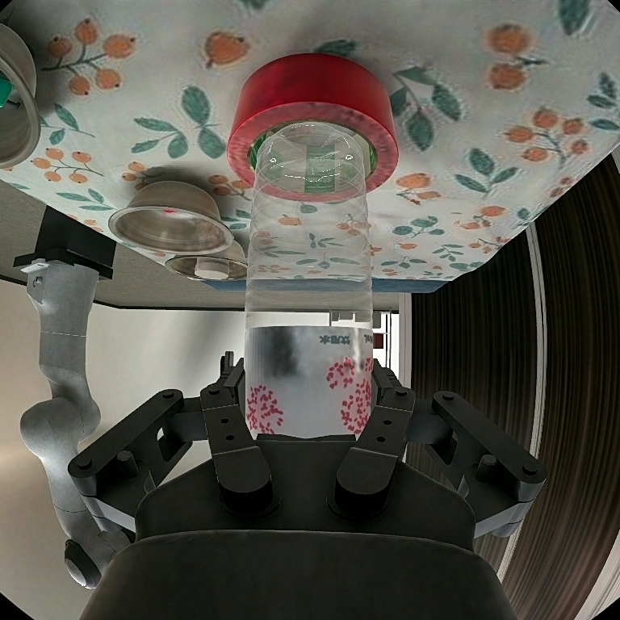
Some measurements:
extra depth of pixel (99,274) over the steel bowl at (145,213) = 23.7 centimeters.
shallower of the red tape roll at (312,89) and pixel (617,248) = The red tape roll at (312,89).
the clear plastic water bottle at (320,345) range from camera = 11.7 centimeters.
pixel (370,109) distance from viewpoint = 12.1 centimeters.
